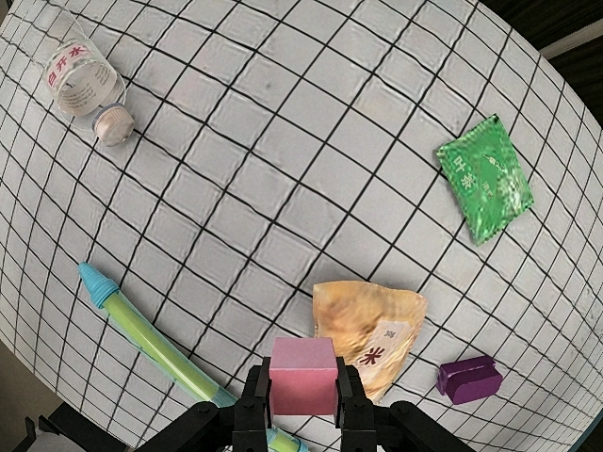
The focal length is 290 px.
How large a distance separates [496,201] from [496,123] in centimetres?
7.5

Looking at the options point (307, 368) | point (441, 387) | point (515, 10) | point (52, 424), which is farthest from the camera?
point (515, 10)

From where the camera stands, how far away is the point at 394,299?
20.9 cm

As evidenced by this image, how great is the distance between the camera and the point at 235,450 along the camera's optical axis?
0.243ft

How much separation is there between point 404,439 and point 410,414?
14 millimetres

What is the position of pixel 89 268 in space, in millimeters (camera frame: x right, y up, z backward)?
(-199, -40, -221)

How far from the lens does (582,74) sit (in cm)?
46.2

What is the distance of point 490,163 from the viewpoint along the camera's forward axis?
8.69 inches

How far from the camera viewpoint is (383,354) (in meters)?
0.214

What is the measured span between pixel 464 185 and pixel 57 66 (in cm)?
37.1

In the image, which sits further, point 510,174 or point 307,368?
point 510,174

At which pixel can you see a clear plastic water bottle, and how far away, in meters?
(82, 75), 0.161 meters

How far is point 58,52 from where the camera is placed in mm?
157

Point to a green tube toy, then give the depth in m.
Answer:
(134, 330), 0.219 m

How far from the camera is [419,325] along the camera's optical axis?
0.227 meters

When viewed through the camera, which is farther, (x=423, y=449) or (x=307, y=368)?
(x=307, y=368)

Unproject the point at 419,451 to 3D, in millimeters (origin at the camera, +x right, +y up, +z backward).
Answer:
(44, -84, -79)

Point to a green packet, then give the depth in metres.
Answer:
(478, 164), 0.221 metres

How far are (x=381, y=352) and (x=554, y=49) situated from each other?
100.6cm

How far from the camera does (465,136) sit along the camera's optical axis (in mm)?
222

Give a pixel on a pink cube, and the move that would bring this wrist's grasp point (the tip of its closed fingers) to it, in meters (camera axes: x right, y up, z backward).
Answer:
[303,384], offset (0.000, 0.006, 0.018)
